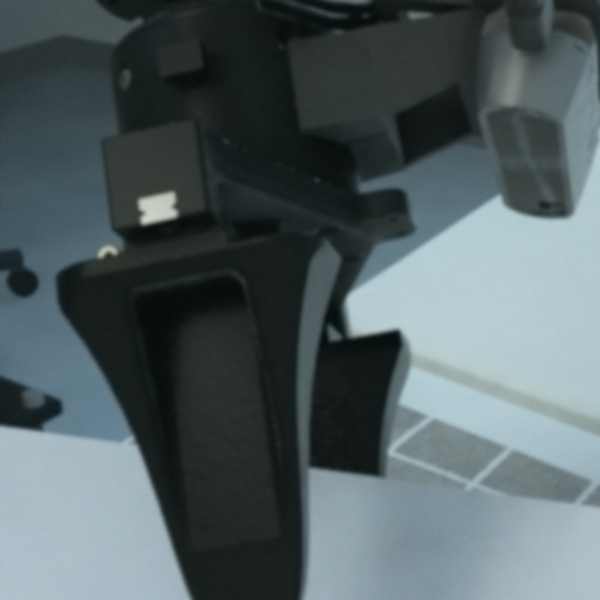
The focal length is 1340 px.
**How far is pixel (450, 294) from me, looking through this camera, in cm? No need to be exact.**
67 centimetres

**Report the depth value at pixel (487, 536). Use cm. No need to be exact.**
33 centimetres

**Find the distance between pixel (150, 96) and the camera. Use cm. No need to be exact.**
31 centimetres

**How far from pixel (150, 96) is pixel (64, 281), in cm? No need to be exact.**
7 centimetres

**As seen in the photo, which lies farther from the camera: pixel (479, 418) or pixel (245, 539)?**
pixel (479, 418)

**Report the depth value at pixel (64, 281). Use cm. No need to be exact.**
26 centimetres

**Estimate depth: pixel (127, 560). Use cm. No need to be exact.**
33 centimetres

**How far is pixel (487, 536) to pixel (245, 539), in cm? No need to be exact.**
9 centimetres

